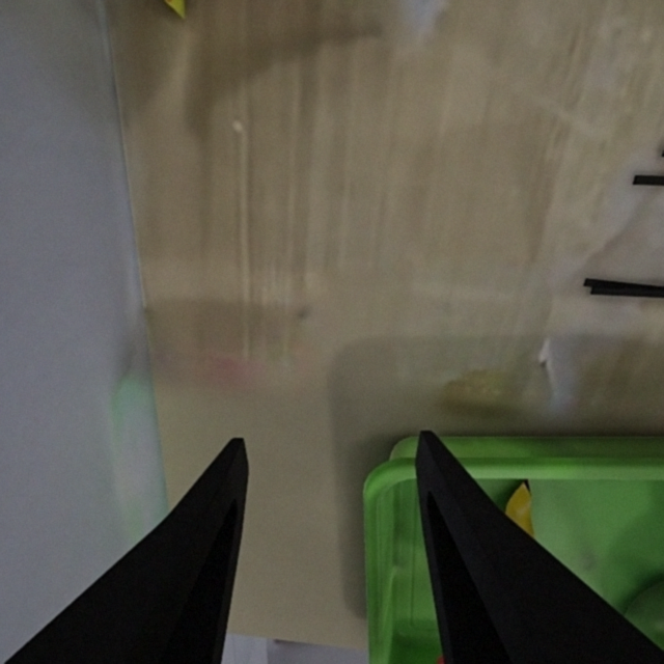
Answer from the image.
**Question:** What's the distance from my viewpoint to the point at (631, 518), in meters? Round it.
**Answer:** ~0.30 m

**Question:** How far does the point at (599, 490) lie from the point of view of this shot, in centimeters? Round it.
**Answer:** ~29 cm

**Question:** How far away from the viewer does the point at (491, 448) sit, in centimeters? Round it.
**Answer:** ~26 cm

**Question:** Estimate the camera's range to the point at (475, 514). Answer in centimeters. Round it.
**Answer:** ~8 cm

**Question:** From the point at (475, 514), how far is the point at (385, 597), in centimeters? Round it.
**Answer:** ~27 cm

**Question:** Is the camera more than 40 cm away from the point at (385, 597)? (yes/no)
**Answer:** no

